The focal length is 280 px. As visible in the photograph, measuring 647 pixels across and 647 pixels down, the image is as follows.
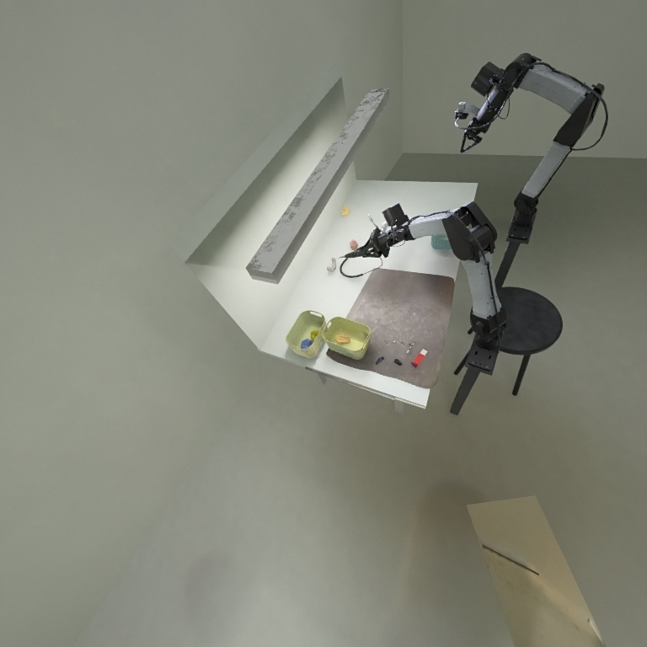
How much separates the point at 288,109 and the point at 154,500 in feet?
7.370

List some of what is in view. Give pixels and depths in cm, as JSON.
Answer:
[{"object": "brown-gray mat", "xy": [382, 296], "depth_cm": 116.8}, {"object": "green woven basket", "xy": [294, 339], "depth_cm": 110.4}]

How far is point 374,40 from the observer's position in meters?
2.039

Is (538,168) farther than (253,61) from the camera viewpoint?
No

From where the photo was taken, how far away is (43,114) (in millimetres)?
785

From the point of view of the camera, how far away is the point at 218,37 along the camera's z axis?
1.121 meters

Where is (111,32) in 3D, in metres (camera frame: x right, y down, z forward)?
(-0.640, -0.880, 0.854)

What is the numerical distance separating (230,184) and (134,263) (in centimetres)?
55.1

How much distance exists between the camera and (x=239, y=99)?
127.6cm

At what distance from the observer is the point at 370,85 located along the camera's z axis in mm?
2166

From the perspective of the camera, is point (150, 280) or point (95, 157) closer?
point (95, 157)

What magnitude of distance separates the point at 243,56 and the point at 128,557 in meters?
2.504

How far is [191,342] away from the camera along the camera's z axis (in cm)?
143.7

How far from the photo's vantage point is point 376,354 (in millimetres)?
1029

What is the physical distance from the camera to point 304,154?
3.806 ft

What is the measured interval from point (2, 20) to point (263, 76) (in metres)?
0.933

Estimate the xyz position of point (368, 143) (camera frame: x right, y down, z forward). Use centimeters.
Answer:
(38.4, -153.1, 240.7)

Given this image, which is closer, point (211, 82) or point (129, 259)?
point (129, 259)
